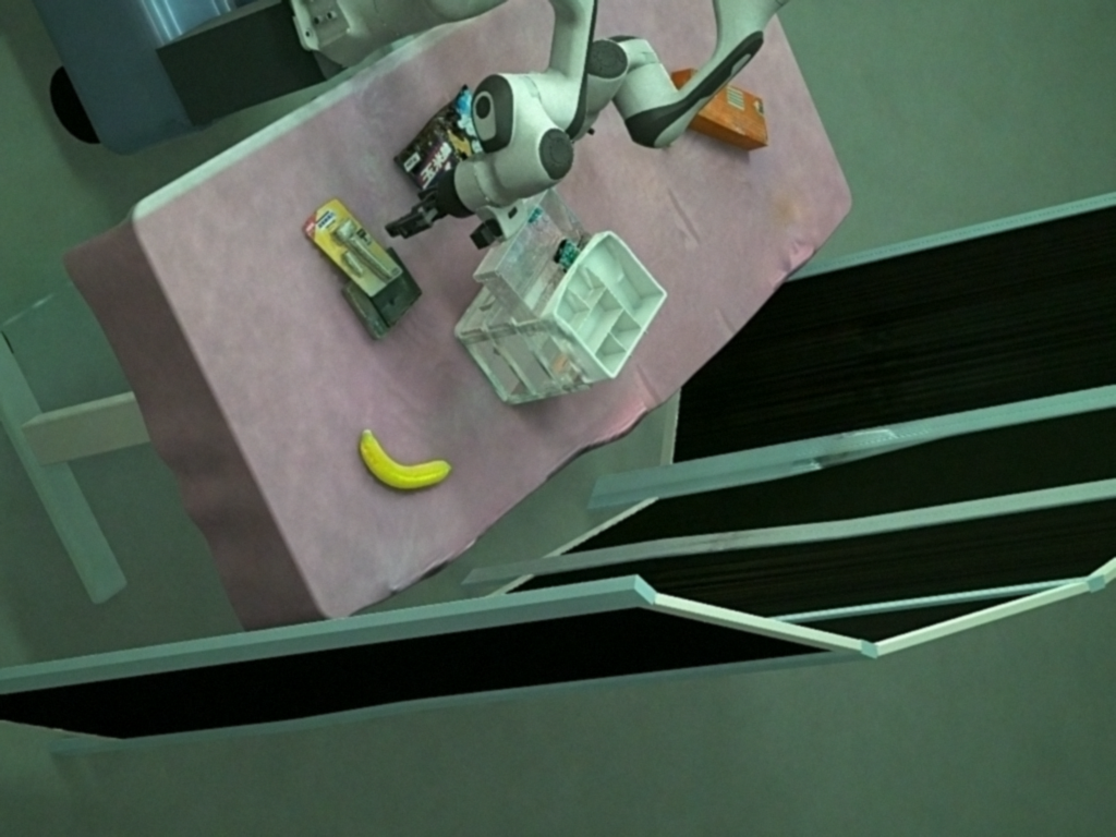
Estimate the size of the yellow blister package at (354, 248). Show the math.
Physical size ≈ 15.9 cm
Endpoints: (317, 211), (389, 283)
Size in pixels = √((389 - 317)² + (283 - 211)²) = 102 px
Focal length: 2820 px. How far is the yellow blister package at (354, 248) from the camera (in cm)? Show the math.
Distance = focal length × physical size / size in pixels = 2820 × 15.9 / 102 = 439.6 cm
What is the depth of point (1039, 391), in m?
5.134
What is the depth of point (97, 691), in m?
4.131
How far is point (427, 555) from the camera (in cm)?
444.0
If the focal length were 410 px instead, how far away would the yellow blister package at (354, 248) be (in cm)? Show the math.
Distance = focal length × physical size / size in pixels = 410 × 15.9 / 102 = 63.9 cm
